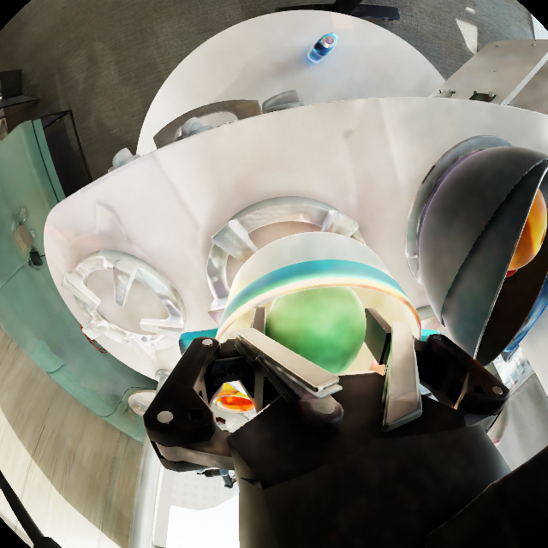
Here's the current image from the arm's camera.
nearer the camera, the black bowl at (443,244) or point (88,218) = black bowl at (443,244)
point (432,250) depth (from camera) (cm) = 14.4
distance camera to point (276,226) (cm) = 18.2
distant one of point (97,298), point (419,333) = point (97,298)
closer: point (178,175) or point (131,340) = point (178,175)
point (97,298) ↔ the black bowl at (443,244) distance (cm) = 28.5
